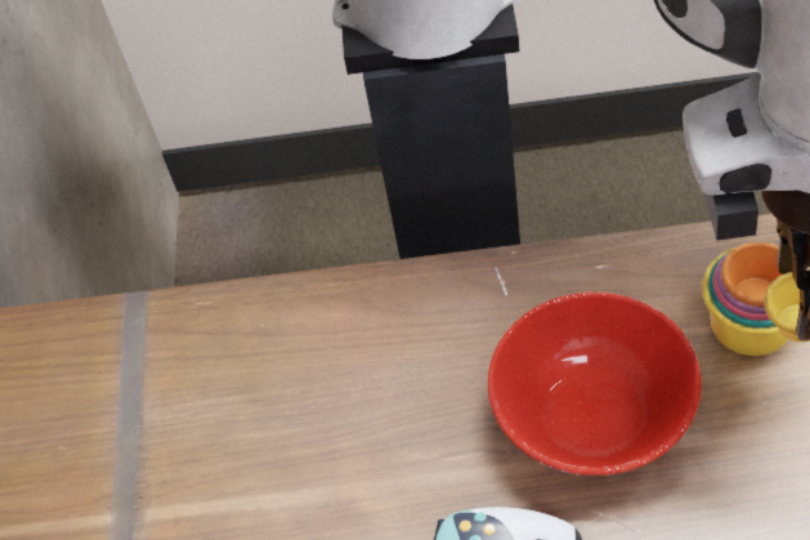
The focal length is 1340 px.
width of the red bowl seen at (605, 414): 163 millimetres
